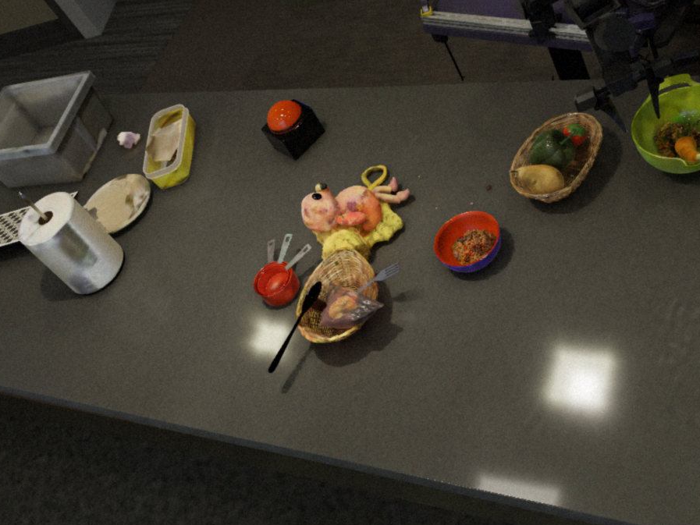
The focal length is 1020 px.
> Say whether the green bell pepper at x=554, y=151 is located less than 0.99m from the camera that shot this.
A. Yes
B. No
B.
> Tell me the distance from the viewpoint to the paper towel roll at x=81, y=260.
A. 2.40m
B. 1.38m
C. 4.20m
A.
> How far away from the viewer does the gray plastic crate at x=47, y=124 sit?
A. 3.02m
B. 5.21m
A.
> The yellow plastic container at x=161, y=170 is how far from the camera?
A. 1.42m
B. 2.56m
B.
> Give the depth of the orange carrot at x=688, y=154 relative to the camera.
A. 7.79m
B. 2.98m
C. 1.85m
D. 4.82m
C.
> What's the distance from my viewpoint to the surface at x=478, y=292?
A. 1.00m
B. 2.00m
B.
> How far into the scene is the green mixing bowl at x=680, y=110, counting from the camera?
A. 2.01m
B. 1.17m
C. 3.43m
A.
